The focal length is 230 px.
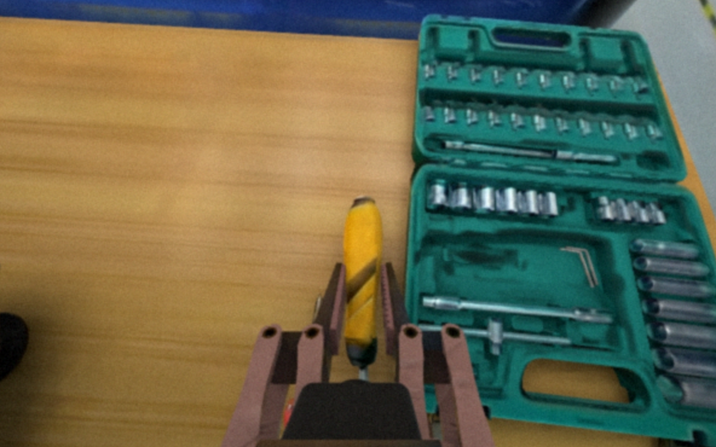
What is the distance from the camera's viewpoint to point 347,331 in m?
0.147

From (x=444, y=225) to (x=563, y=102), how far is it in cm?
18.9

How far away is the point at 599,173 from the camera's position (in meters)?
0.202

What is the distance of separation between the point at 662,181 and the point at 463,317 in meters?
0.222

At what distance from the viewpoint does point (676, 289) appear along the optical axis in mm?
167

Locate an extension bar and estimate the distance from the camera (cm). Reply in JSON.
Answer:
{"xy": [503, 307], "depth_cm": 17.0}

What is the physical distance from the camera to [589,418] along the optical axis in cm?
14.8

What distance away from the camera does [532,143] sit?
0.217 m

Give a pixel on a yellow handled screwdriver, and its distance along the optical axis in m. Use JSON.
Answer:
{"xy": [365, 267], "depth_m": 0.152}

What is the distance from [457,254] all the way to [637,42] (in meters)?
0.328

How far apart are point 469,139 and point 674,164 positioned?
190mm

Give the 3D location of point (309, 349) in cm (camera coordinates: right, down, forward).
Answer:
(-1.9, 5.1, 9.3)

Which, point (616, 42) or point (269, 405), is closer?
point (269, 405)

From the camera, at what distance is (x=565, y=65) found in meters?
0.246

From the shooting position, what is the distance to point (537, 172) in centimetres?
20.3

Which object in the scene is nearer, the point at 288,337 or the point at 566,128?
the point at 288,337

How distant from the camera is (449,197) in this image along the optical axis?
0.197 meters

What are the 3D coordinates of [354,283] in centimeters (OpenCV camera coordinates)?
(-0.1, 4.0, 15.2)
